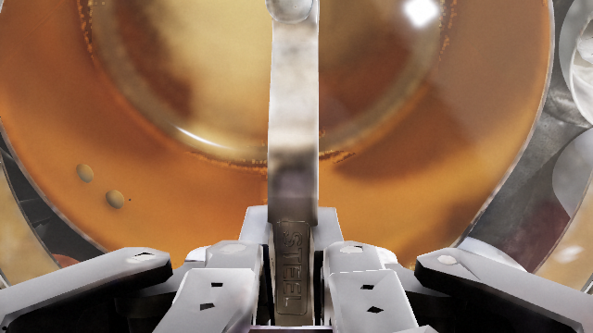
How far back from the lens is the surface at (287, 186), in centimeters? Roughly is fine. Approximately 16 centimeters
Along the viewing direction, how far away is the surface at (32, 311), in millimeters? Approximately 106 millimeters
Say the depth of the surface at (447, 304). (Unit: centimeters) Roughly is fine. Approximately 13 centimeters
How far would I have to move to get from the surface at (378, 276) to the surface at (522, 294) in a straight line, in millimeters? Approximately 26 millimeters
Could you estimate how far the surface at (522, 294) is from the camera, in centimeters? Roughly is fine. Approximately 11 centimeters
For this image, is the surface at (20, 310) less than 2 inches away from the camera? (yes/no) No
